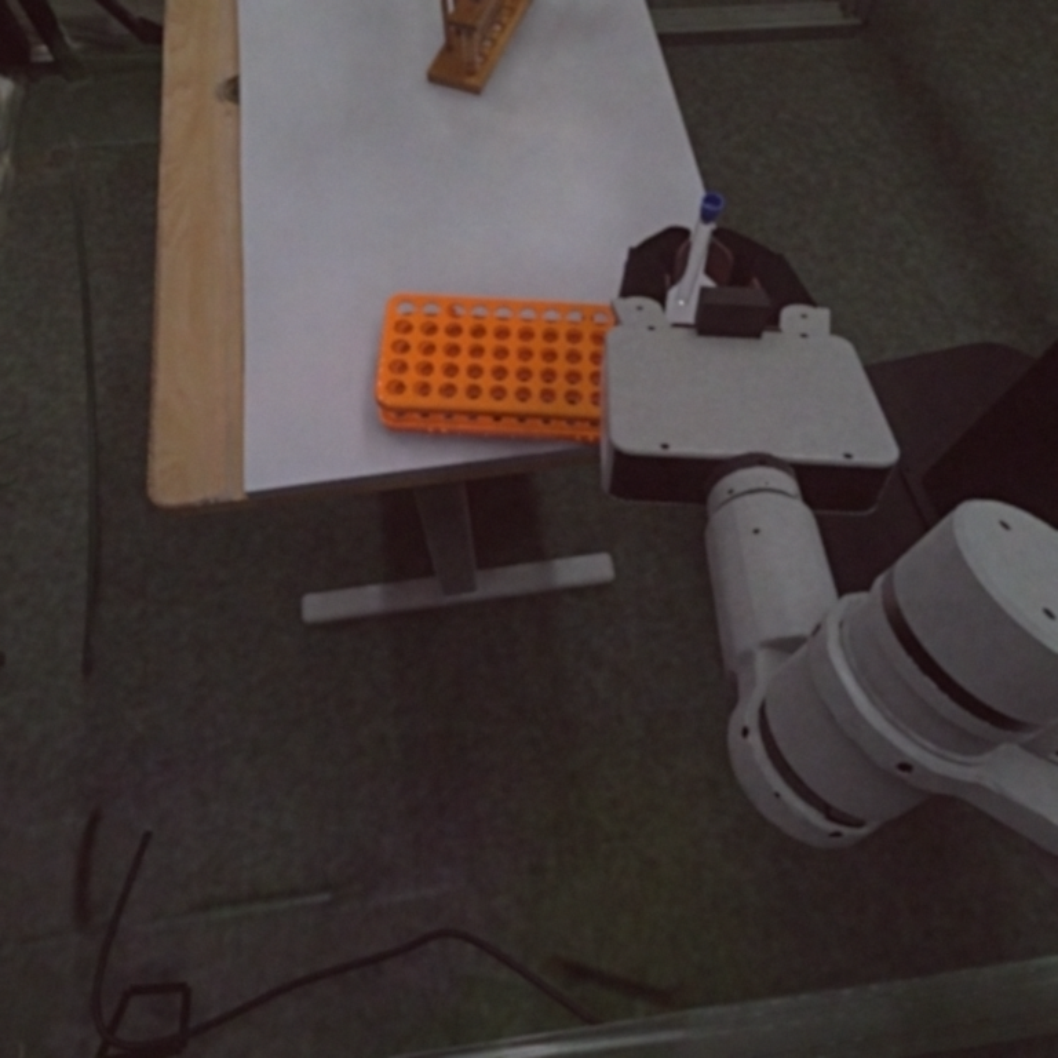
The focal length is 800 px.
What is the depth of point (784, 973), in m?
1.084
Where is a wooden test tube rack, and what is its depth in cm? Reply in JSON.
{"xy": [455, 65], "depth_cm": 92.3}
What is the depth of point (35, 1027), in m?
1.048
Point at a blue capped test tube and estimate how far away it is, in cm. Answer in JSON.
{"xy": [685, 296], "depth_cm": 66.6}
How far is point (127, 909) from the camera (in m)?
1.106
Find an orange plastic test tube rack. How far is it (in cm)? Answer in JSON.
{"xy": [455, 335], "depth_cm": 77.8}
